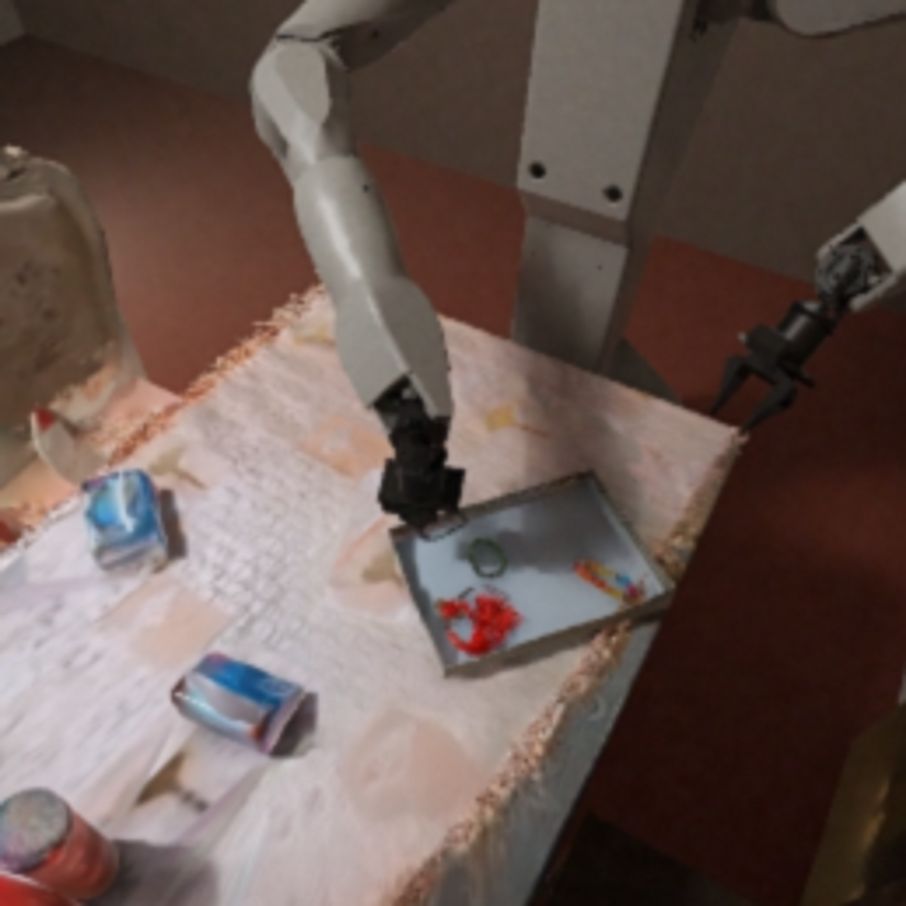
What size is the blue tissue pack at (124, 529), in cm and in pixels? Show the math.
True size ≈ 14.2 cm
Edges: (113, 472), (132, 566)
Size in pixels = √((132 − 113)² + (566 − 472)²) = 96 px
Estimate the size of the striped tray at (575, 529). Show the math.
True size ≈ 33.3 cm
Edges: (413, 604), (636, 533)
Size in pixels = √((636 − 413)² + (604 − 533)²) = 234 px
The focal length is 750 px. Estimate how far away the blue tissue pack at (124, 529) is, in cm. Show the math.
Distance from the camera = focal length × true size / size in pixels = 750 × 14.2 / 96 = 110.9 cm
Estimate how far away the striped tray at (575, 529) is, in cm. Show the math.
Distance from the camera = focal length × true size / size in pixels = 750 × 33.3 / 234 = 106.7 cm
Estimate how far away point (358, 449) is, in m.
1.193
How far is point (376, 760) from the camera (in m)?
0.902
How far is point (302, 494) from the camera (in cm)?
113.9
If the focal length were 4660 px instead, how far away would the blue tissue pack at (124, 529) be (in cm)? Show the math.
Distance from the camera = focal length × true size / size in pixels = 4660 × 14.2 / 96 = 689.3 cm
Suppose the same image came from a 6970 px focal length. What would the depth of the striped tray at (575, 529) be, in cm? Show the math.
Distance from the camera = focal length × true size / size in pixels = 6970 × 33.3 / 234 = 991.9 cm
